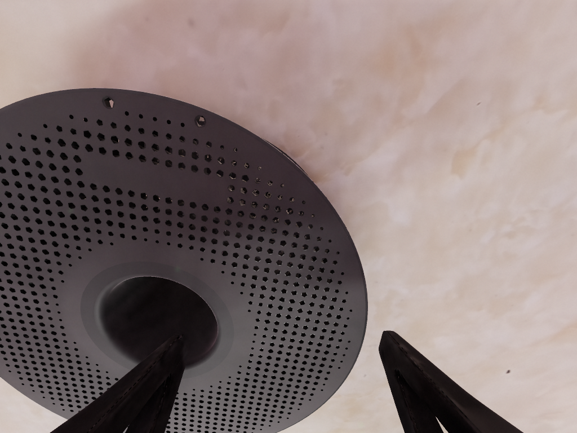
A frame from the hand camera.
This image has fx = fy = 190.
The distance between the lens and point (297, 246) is 79 millimeters.
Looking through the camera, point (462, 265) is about 158 millimeters away.
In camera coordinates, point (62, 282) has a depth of 85 millimeters.
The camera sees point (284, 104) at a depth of 122 millimeters.
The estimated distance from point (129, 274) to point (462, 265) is 225 millimeters.
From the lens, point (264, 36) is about 112 millimeters away.
